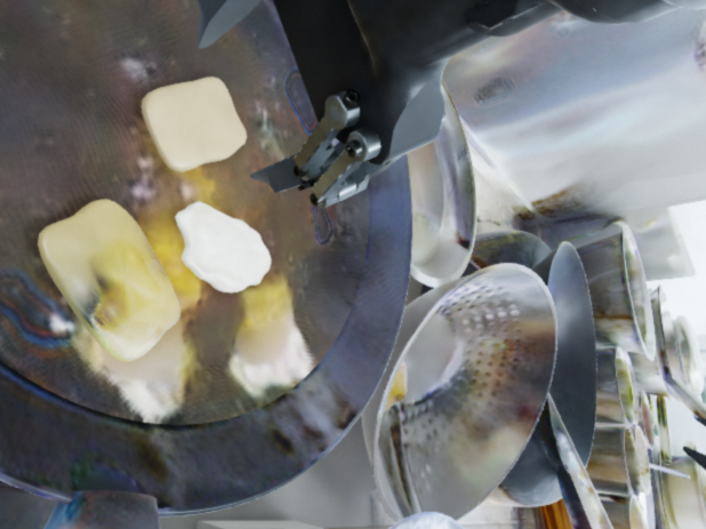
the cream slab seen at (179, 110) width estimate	5 centimetres
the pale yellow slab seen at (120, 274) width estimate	5 centimetres
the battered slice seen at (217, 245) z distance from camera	29 centimetres
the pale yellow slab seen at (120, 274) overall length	7 centimetres
